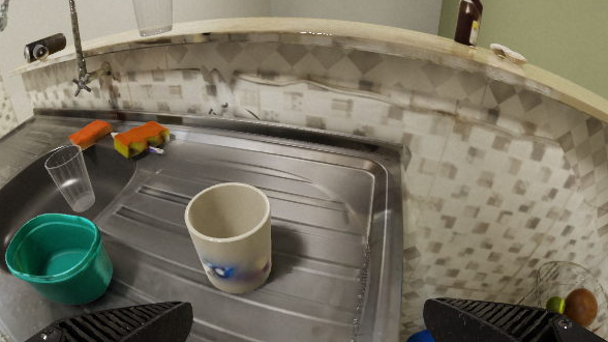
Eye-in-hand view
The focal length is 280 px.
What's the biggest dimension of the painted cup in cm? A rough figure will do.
11 centimetres or so.

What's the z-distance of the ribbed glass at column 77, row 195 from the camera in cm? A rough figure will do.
Depth: 46 centimetres.

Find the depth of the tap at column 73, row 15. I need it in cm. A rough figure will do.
Close to 38 centimetres.

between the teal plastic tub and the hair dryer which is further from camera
The hair dryer, by depth.

